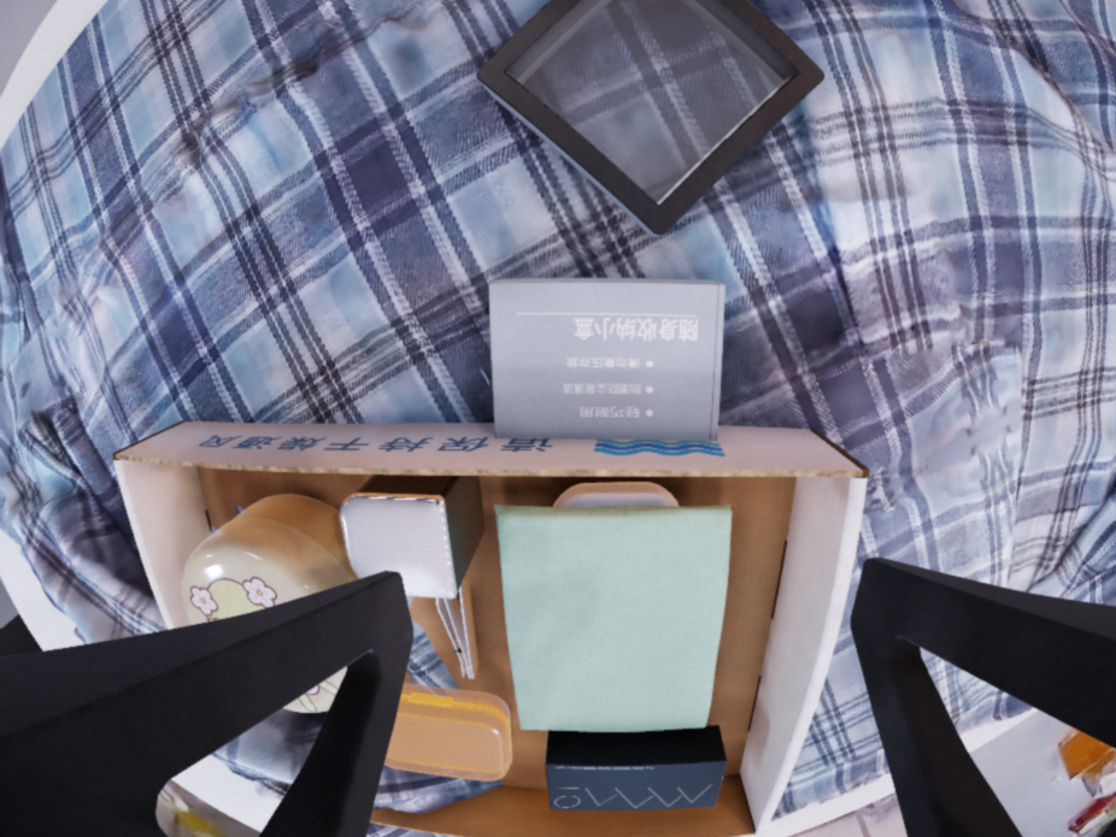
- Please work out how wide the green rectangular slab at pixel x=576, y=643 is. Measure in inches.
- 2.8 inches
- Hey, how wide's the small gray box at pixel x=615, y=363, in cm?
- 4.6 centimeters
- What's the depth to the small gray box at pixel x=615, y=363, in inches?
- 6.0 inches
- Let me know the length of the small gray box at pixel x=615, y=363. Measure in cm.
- 6.5 centimeters
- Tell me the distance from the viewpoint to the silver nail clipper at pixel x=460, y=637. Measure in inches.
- 7.4 inches
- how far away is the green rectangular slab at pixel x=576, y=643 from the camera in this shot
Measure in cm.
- 17.5 centimeters
